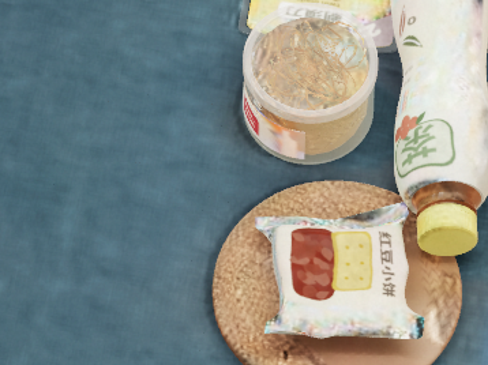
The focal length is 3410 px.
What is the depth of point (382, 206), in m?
2.190
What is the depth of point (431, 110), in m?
2.160
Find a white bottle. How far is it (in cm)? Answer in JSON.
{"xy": [431, 53], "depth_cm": 218.6}
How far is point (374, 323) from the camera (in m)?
2.119
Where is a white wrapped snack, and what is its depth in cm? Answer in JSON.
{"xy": [361, 281], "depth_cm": 213.3}
